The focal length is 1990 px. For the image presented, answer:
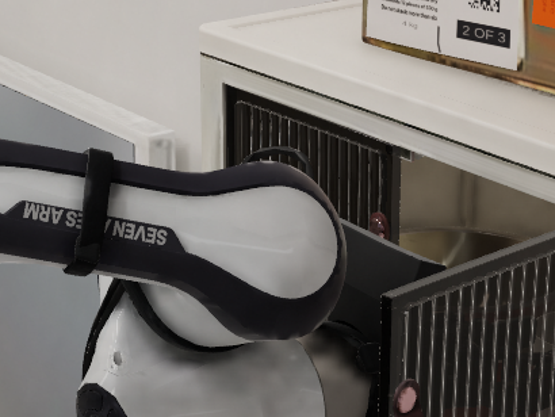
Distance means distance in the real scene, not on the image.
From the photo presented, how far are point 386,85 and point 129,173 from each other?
323 millimetres

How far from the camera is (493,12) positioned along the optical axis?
4.453ft

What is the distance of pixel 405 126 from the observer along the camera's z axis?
1.34m

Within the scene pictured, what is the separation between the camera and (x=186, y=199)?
3.566ft

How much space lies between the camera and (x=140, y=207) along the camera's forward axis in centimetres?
107.5

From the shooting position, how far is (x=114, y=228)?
106.6 centimetres

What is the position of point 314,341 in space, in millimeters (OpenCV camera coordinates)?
(23, 81, 1212)

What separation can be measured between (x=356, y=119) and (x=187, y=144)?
0.80 meters

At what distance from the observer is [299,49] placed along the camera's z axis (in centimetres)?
145.6

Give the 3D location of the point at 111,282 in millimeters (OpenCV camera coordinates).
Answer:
(-97, 43, 1171)

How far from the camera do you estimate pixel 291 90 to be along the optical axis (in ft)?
4.71

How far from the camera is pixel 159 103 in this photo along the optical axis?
219.2 cm

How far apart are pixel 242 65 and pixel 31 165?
0.44 meters

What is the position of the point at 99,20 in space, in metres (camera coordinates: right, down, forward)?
(-0.200, -0.211, 2.257)

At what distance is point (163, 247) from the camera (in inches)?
42.31
